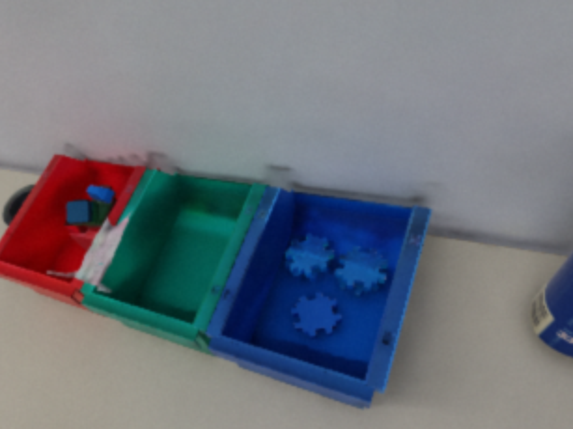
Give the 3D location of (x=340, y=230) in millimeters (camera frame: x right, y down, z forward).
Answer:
(38, 19, 426)

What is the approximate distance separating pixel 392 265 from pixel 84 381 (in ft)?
0.981

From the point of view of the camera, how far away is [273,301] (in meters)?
0.399

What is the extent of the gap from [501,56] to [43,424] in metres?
0.438

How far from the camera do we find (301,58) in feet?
1.040

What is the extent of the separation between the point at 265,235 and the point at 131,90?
17.1 cm

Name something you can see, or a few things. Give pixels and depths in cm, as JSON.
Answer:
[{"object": "blue bin", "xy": [374, 325], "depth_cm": 37.9}, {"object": "green bin", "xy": [191, 237], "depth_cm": 45.0}, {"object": "red bin", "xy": [45, 250], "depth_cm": 43.6}]

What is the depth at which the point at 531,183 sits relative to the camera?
364 mm

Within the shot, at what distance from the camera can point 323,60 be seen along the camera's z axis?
0.315 metres

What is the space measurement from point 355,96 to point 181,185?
20.9 centimetres

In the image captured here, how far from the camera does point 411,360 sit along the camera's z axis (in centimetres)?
36.3

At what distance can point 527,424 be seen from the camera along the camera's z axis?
0.333 m

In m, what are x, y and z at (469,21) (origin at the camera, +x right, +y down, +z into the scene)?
(0.085, -0.096, 0.279)

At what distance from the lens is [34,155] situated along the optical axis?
51.4 cm

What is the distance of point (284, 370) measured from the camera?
293 millimetres
